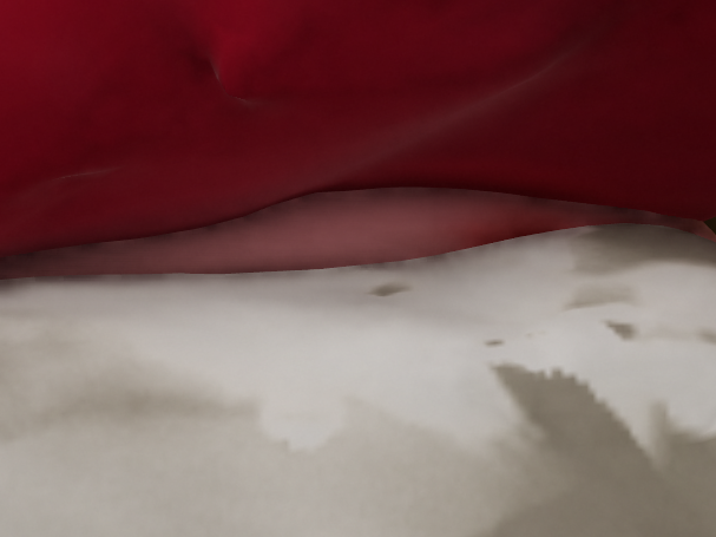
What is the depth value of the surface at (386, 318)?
About 480 mm.
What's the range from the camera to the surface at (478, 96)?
The depth is 479 mm.
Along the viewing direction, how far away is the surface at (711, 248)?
That's 500 mm.
